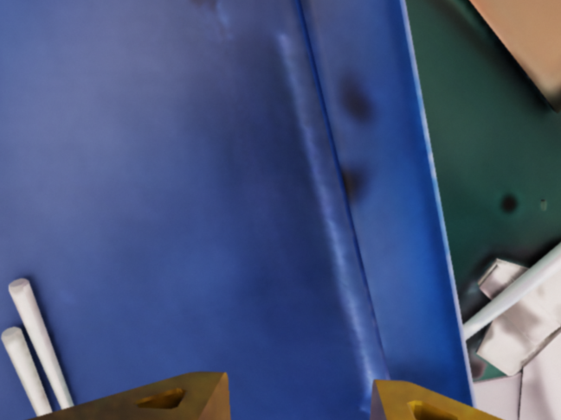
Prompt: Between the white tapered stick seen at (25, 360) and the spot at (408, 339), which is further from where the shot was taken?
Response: the white tapered stick seen at (25, 360)

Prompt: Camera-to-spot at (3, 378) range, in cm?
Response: roughly 19.9 centimeters

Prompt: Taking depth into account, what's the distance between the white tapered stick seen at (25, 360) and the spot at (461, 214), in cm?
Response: roughly 13.3 centimeters

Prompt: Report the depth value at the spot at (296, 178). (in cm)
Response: roughly 17.3 centimeters

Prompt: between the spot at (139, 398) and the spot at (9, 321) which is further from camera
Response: the spot at (9, 321)

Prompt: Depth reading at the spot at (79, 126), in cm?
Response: roughly 16.8 centimeters

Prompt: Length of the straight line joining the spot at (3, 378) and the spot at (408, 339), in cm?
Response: roughly 14.6 centimeters

